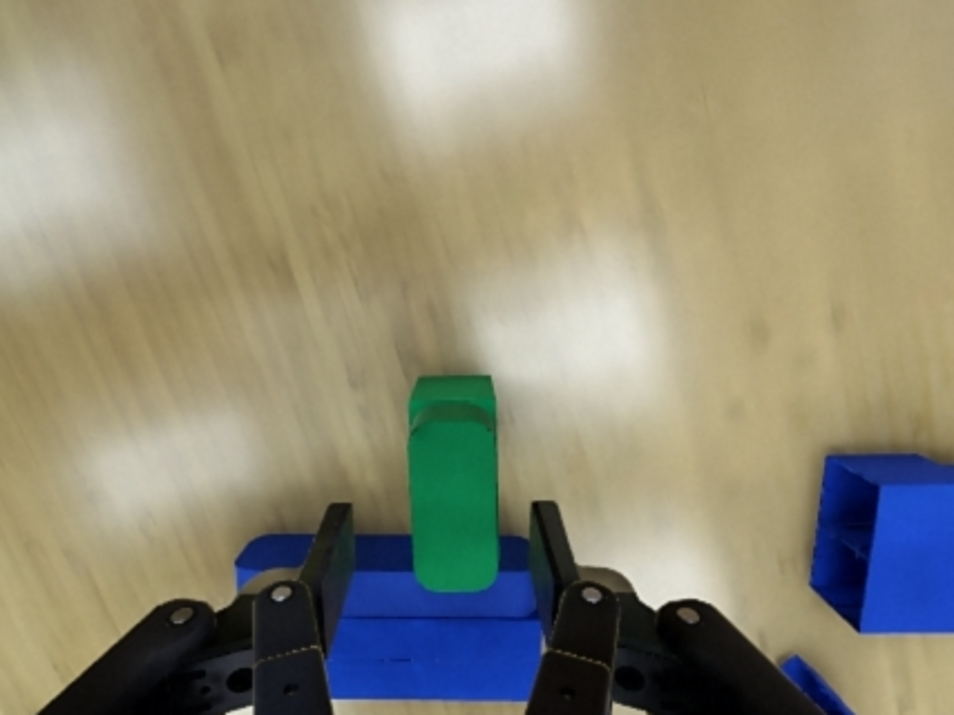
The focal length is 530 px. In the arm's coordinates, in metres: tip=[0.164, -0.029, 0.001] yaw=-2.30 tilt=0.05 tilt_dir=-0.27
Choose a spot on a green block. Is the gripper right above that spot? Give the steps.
Green block: pixel (461, 465)
Spot straight below the gripper: (442, 514)
Error right in the image ≈ 0.007 m
Error up in the image ≈ 0.017 m
Image right, in the arm's axes = (cos(yaw), sin(yaw)) = (cos(-2.30), sin(-2.30)) = (-0.666, -0.746)
Image up, in the arm's axes = (-sin(yaw), cos(yaw)) = (0.746, -0.666)
Move = error right × image right + error up × image up = 0.007 × (-0.666, -0.746) + 0.017 × (0.746, -0.666) = (0.008, -0.017) m
New position = tip + move = (0.164, -0.029) + (0.008, -0.017) = (0.172, -0.046) m
Length of the move = √(0.008² + (-0.017)²) = 0.019 m
Lined up (within 0.02 m)? 0.019 < 0.02, so yes
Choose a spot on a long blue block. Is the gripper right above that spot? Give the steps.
Long blue block: pixel (356, 675)
Spot straight below the gripper: (442, 514)
Error right in the image ≈ -0.037 m
Error up in the image ≈ -0.085 m
Image right, in the arm's axes = (cos(yaw), sin(yaw)) = (cos(-2.30), sin(-2.30)) = (-0.666, -0.746)
Image up, in the arm's axes = (-sin(yaw), cos(yaw)) = (0.746, -0.666)
Move = error right × image right + error up × image up = -0.037 × (-0.666, -0.746) + (-0.085) × (0.746, -0.666) = (-0.039, 0.084) m
New position = tip + move = (0.164, -0.029) + (-0.039, 0.084) = (0.125, 0.055) m
Length of the move = √((-0.039)² + 0.084²) = 0.093 m
Lined up (within 0.02 m)? 0.093 ≥ 0.02, so no
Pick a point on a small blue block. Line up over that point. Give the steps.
Small blue block: pixel (950, 557)
Spot straight below the gripper: (442, 514)
Error right in the image ≈ 0.190 m
Error up in the image ≈ -0.030 m
Image right, in the arm's axes = (cos(yaw), sin(yaw)) = (cos(-2.30), sin(-2.30)) = (-0.666, -0.746)
Image up, in the arm's axes = (-sin(yaw), cos(yaw)) = (0.746, -0.666)
Move = error right × image right + error up × image up = 0.190 × (-0.666, -0.746) + (-0.030) × (0.746, -0.666) = (-0.149, -0.122) m
New position = tip + move = (0.164, -0.029) + (-0.149, -0.122) = (0.015, -0.151) m
Length of the move = √((-0.149)² + (-0.122)²) = 0.193 m
Already lined up (within 0.02 m)? 0.193 ≥ 0.02, so no
